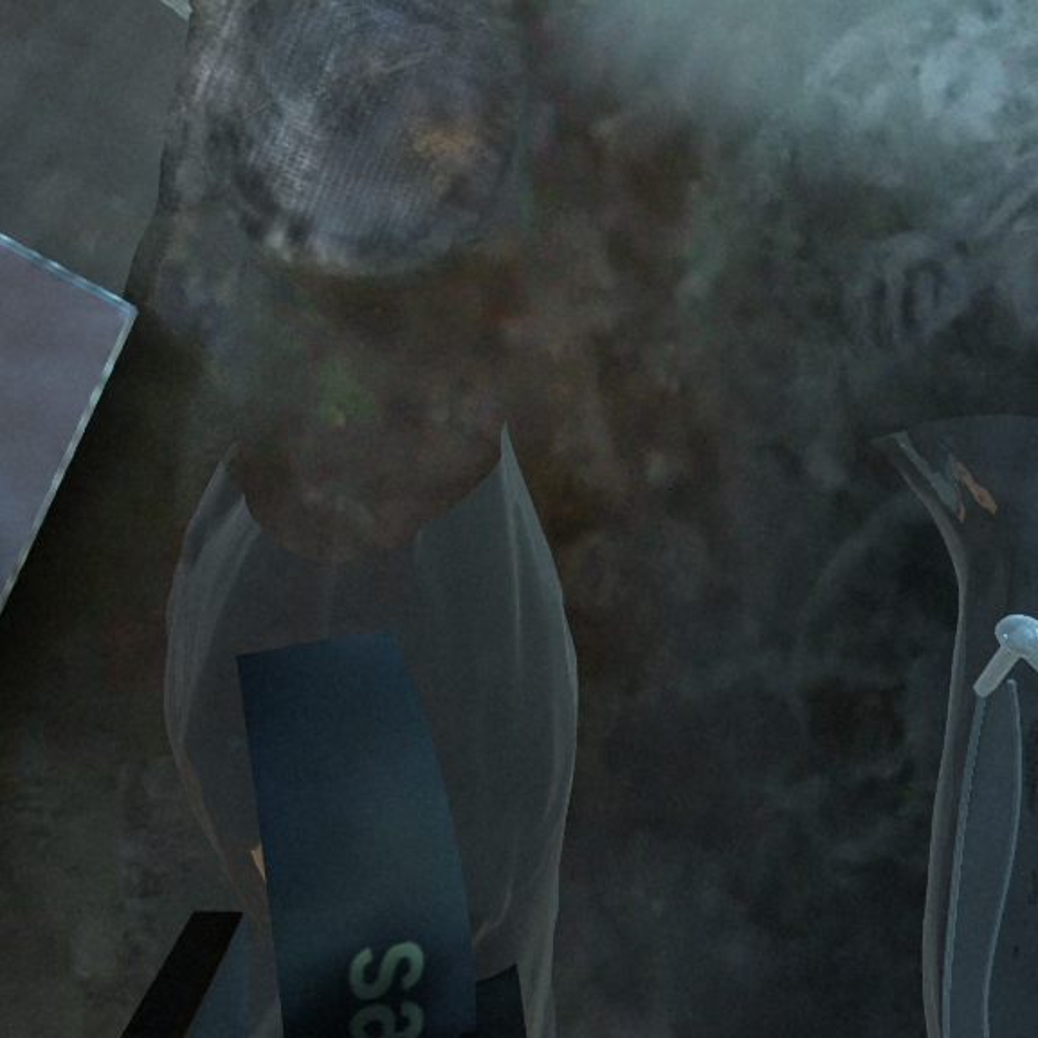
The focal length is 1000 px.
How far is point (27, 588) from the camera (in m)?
0.20
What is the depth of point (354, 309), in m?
0.20
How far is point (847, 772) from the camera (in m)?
0.20
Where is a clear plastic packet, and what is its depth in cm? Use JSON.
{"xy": [343, 806], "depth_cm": 9.5}
